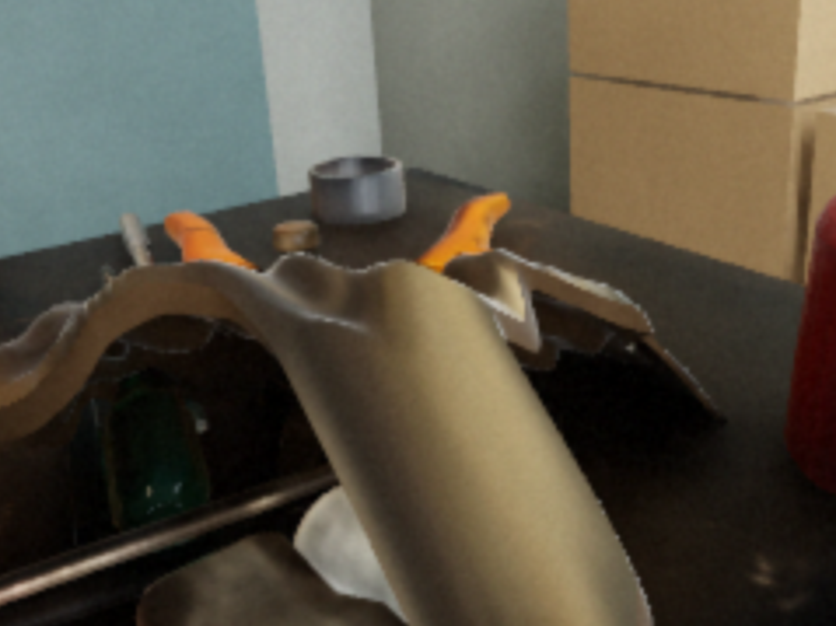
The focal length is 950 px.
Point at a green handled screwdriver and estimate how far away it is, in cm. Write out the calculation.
Position in the image: (169, 484)
Edges: (105, 459), (198, 437)
Size in pixels = sqrt((198 - 105)**2 + (459 - 437)**2) = 96 px
True size ~ 2.3 cm
Distance = focal length * true size / size in pixels = 950 * 2.3 / 96 = 22.8 cm
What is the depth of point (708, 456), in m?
0.260
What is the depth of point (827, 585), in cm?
20.8
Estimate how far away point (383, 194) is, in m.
0.474
